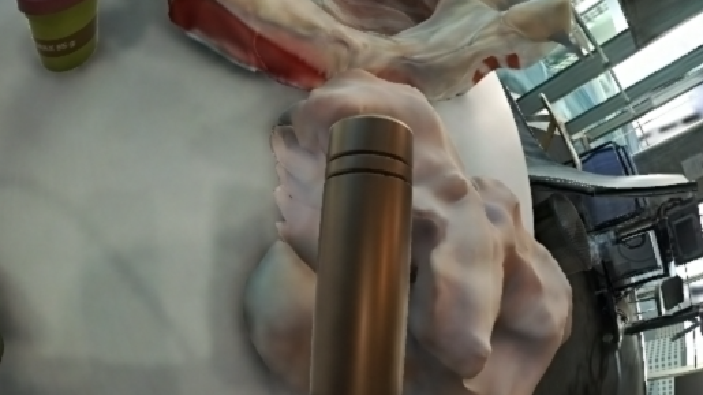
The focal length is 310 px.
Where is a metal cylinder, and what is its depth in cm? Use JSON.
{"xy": [355, 231], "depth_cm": 7.5}
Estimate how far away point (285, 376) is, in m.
0.119
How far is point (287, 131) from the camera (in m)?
0.170
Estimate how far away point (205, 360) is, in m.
0.112
